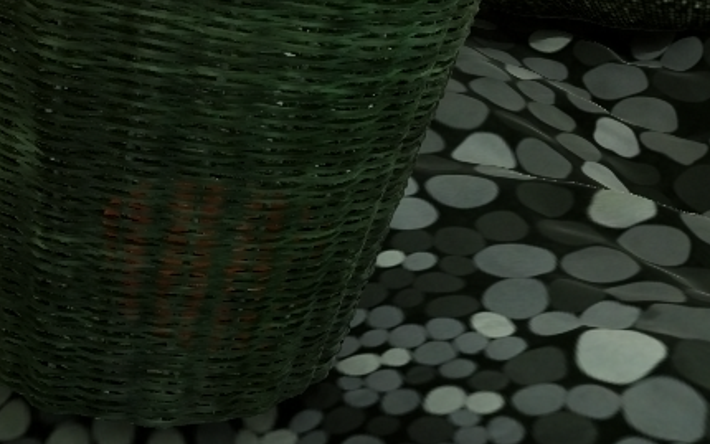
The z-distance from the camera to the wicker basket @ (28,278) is 549 millimeters.
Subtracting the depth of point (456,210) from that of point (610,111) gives 206 millimeters.
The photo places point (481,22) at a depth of 1107 millimeters.
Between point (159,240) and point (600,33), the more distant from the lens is point (600,33).
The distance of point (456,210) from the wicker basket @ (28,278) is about 312 millimeters.
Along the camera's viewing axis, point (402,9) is 497 millimeters out.
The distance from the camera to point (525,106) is 934 millimeters.
